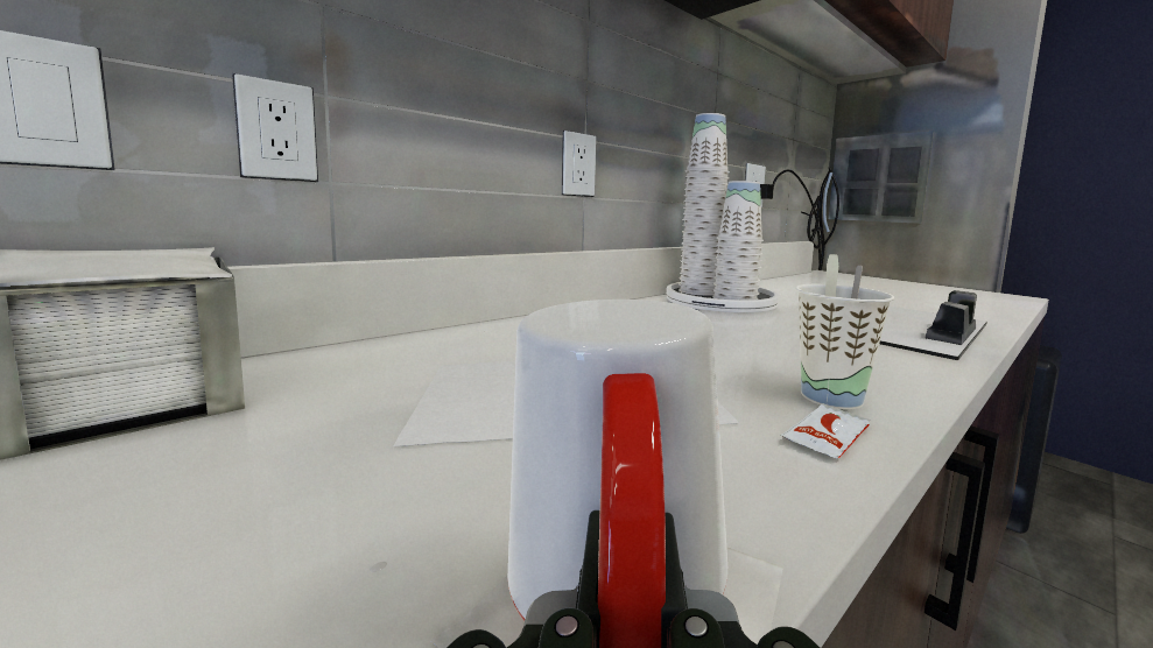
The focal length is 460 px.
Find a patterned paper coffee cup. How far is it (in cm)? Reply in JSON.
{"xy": [849, 359], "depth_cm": 43.6}
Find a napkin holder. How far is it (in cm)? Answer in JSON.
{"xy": [0, 428], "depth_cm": 30.9}
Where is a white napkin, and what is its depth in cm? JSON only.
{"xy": [456, 410], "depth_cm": 40.8}
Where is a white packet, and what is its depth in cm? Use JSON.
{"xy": [824, 436], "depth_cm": 37.3}
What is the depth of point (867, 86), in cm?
148.3
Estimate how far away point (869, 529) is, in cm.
27.8
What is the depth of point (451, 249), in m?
0.697
